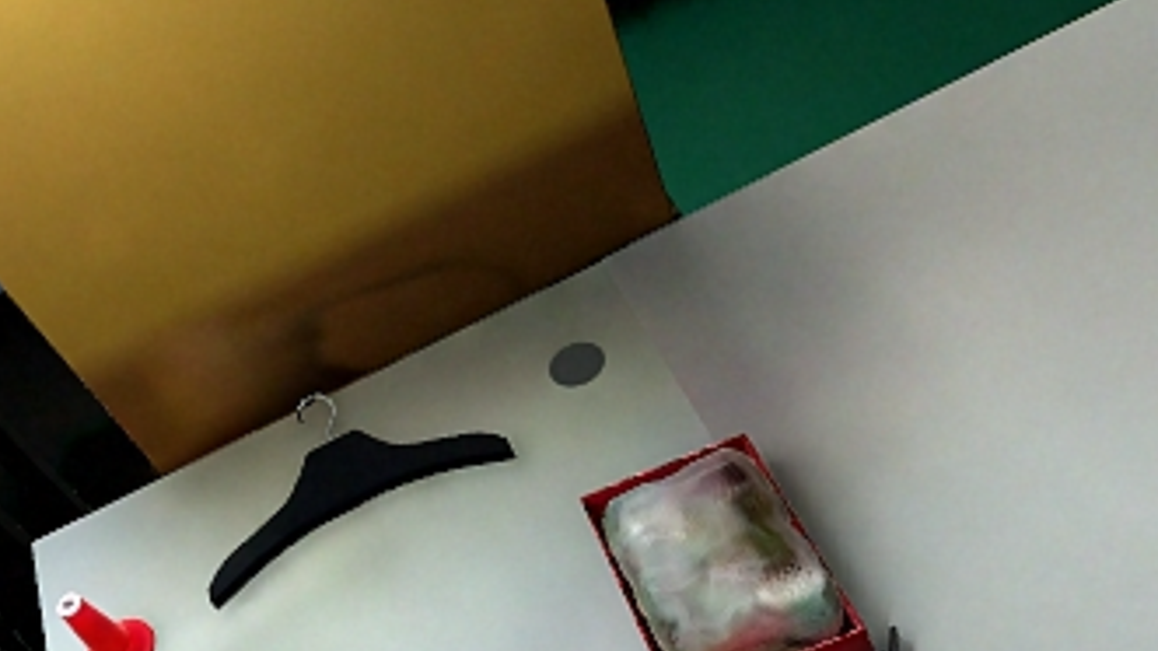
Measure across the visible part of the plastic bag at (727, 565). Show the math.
Physical span ≈ 13.1 cm
Edge pixels: (640, 609), (796, 531)
Span in the image = √((796 − 640)² + (609 − 531)²) = 174 px
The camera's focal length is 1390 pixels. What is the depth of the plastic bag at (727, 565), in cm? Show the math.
Depth = focal length × physical span / span in the image = 1390 × 13.1 / 174 = 104.6 cm
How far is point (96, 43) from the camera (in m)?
1.080
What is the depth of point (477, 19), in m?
1.183
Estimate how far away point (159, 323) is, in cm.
127.6
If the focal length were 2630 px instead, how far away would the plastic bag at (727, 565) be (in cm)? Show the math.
Depth = focal length × physical span / span in the image = 2630 × 13.1 / 174 = 198.0 cm
